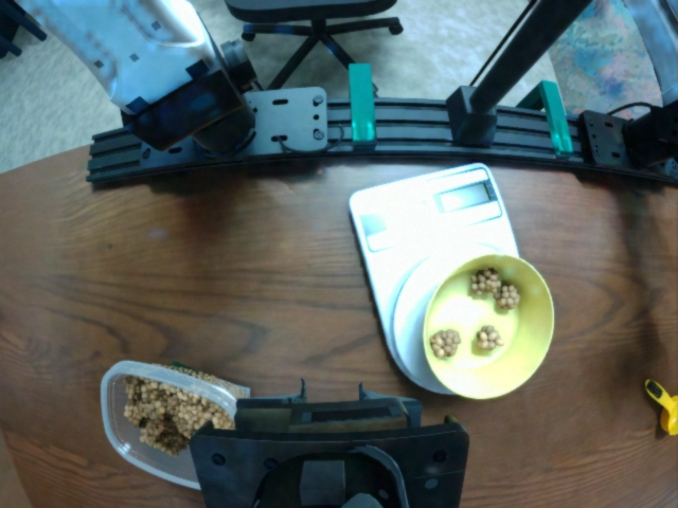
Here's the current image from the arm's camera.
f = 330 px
Of the spot at pixel (362, 415) and the spot at pixel (420, 178), the one with the larger depth is the spot at pixel (420, 178).
Comparing how far the spot at pixel (185, 402) and the spot at pixel (638, 192) are from the camera, the farther is the spot at pixel (638, 192).
The depth of the clear plastic container at (161, 466) is 251 millimeters.
